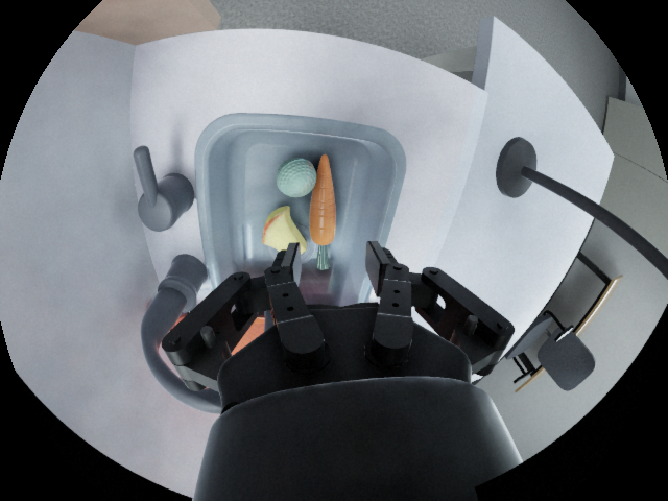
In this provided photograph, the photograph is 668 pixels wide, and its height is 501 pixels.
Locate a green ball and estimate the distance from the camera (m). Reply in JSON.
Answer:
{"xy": [296, 175], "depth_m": 0.205}

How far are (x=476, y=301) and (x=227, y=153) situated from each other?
234 millimetres

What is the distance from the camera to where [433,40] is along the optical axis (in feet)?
2.096

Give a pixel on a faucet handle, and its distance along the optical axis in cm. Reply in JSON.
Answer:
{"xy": [156, 203], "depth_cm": 13.1}

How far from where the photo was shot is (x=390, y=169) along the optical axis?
0.647 feet

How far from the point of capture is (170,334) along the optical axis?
0.227ft

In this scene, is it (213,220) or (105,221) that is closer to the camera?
(105,221)

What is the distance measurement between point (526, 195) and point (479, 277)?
0.142 metres

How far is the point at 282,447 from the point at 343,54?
0.684 ft

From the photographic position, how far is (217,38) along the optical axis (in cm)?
10.9

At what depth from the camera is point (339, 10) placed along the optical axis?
1.800 ft

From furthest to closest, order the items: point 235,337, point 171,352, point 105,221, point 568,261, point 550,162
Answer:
point 568,261, point 550,162, point 105,221, point 235,337, point 171,352

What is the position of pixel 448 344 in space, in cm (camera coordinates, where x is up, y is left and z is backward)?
(-3.2, -3.9, -6.9)

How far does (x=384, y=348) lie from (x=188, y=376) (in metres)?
0.072

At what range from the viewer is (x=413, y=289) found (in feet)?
0.375

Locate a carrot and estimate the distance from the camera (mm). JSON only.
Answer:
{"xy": [323, 196], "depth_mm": 235}

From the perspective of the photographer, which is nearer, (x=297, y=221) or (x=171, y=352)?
(x=171, y=352)

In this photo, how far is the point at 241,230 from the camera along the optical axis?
0.264 metres

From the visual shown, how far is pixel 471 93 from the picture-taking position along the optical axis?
16.1 centimetres

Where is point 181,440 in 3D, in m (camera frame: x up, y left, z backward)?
(-0.249, 0.200, -0.188)
